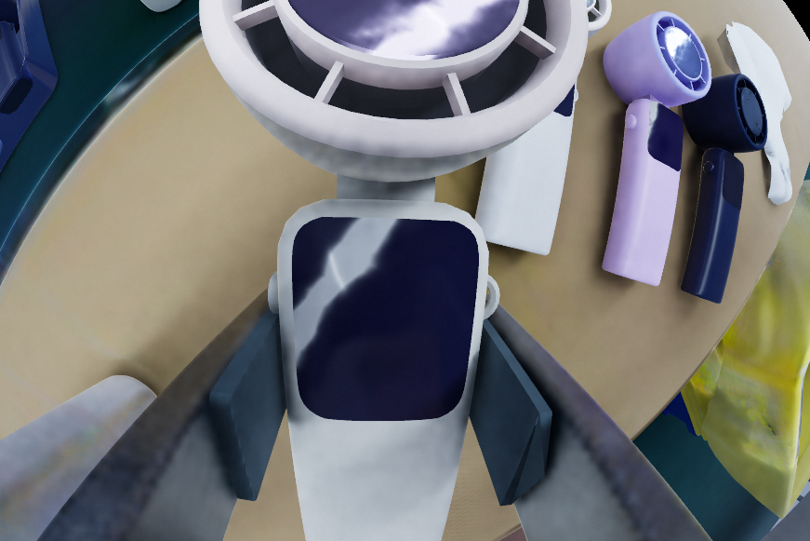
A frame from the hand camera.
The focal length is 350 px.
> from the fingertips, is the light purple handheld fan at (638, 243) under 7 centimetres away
No
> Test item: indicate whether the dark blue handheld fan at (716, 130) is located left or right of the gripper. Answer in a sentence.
Pretty sure it's right.
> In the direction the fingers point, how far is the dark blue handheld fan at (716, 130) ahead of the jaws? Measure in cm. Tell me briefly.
Around 8 centimetres to go.
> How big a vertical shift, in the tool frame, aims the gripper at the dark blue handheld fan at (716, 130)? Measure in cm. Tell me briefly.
9 centimetres up.
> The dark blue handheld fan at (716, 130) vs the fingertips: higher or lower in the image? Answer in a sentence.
In the image, the dark blue handheld fan at (716, 130) appears higher than the fingertips.
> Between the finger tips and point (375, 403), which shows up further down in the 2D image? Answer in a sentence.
In the 2D image, point (375, 403) appears further down.
